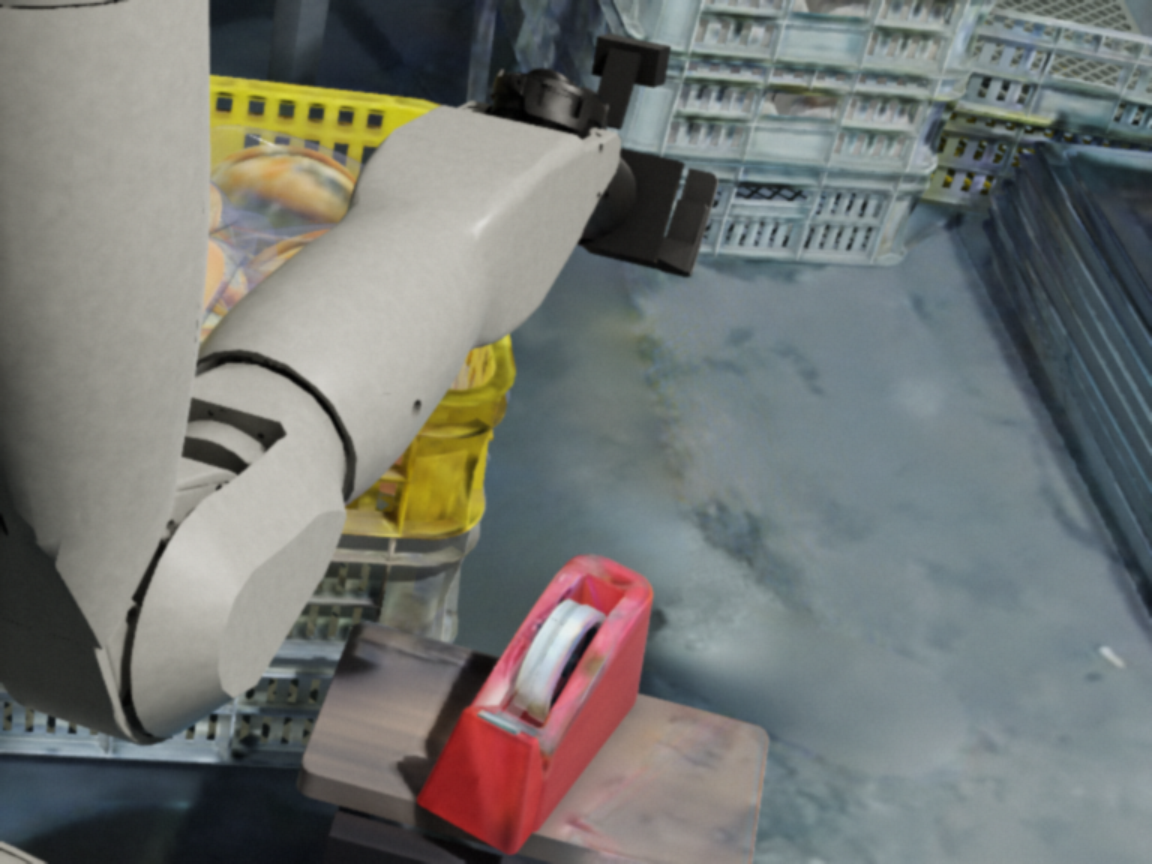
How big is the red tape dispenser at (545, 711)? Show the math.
True span ≈ 22.2 cm
Edges: (465, 830), (638, 574)
Span in pixels = √((638 − 465)² + (830 − 574)²) = 309 px
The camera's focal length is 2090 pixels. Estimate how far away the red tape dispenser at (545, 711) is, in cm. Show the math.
Distance from the camera = focal length × true span ÷ span in pixels = 2090 × 22.2 ÷ 309 = 150.2 cm
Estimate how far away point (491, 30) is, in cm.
244.4
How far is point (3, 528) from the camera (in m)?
0.760
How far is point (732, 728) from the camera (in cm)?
156.1
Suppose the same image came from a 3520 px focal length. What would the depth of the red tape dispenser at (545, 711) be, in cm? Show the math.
Distance from the camera = focal length × true span ÷ span in pixels = 3520 × 22.2 ÷ 309 = 252.9 cm
